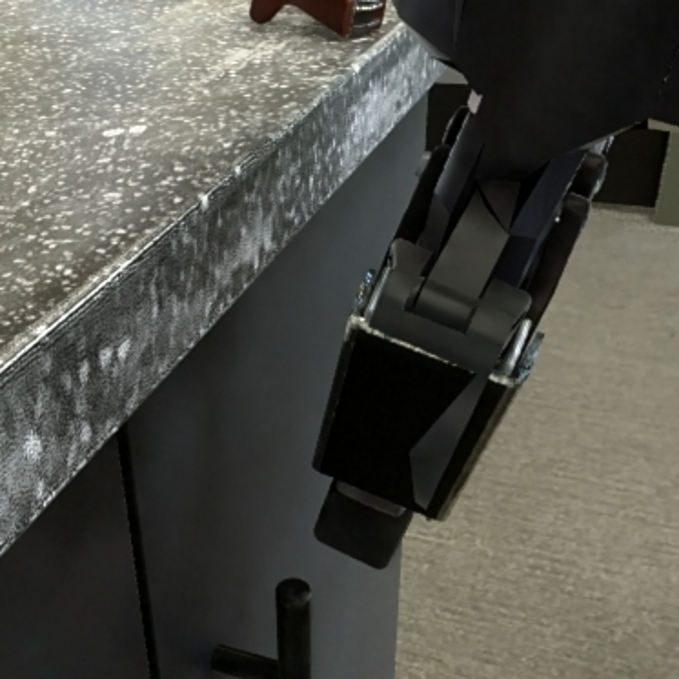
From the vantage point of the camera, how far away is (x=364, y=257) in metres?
0.44

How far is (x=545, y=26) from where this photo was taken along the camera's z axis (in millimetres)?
177

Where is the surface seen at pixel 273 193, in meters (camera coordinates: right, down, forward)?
(-0.019, -0.040, 0.285)

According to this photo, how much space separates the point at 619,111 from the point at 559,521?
137.9cm

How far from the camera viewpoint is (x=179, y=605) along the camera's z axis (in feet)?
0.97

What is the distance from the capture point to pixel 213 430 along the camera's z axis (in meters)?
0.30

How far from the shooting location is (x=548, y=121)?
0.600 feet

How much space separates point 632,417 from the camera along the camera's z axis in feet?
5.74

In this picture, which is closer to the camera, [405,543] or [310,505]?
[310,505]

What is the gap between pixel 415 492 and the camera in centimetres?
21.0

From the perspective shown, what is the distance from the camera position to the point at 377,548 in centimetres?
25.6

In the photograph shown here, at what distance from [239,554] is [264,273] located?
0.10 meters

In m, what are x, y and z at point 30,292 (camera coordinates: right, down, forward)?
(-0.061, -0.009, 0.194)

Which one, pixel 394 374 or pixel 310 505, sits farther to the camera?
pixel 310 505

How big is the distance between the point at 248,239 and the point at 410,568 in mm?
1183
